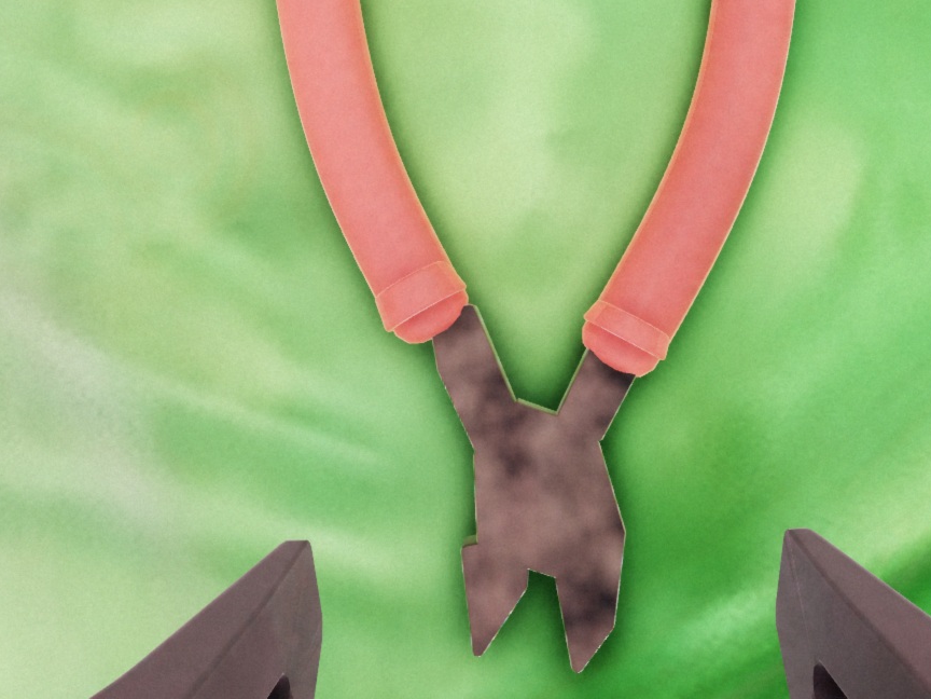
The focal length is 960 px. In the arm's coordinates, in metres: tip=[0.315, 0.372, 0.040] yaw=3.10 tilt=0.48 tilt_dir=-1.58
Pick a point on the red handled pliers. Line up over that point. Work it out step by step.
Red handled pliers: at (551, 521)
Going straight down, the gripper lands at: (548, 472)
Error right in the image ≈ 0.000 m
Error up in the image ≈ -0.010 m
Image right, in the arm's axes = (cos(yaw), sin(yaw)) = (cos(3.10), sin(3.10)) = (-0.999, 0.042)
Image up, in the arm's axes = (-sin(yaw), cos(yaw)) = (-0.042, -0.999)
Move = error right × image right + error up × image up = 0.000 × (-0.999, 0.042) + (-0.010) × (-0.042, -0.999) = (0.000, 0.010) m
New position = tip + move = (0.315, 0.372) + (0.000, 0.010) = (0.315, 0.382) m
Length of the move = √(0.000² + 0.010²) = 0.010 m
Lined up to begin with (within 0.02 m)? 0.010 < 0.02, so yes
